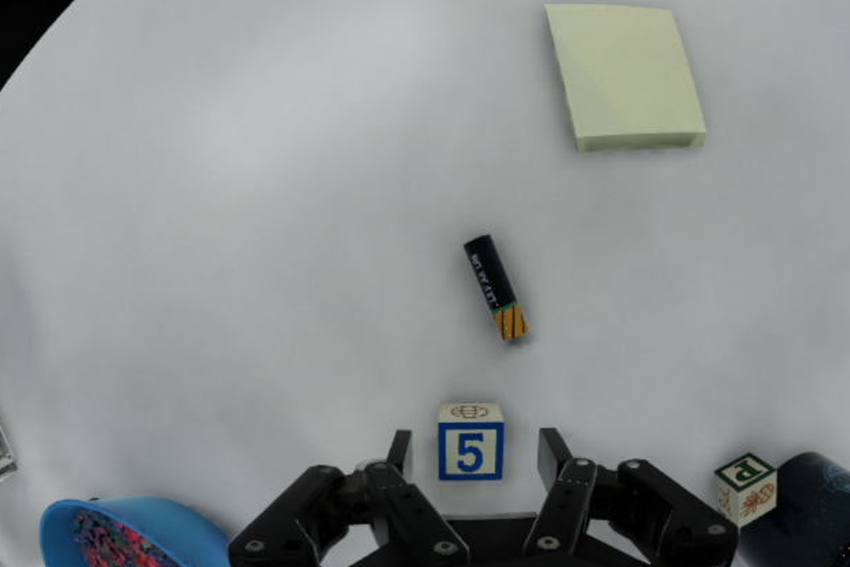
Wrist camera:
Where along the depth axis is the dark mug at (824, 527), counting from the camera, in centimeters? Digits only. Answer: 15.6
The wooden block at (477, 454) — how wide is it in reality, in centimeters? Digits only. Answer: 2.9
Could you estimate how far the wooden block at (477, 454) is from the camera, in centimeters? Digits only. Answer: 18.8
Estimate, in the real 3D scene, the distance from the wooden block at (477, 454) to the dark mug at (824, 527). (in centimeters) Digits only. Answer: 20.6
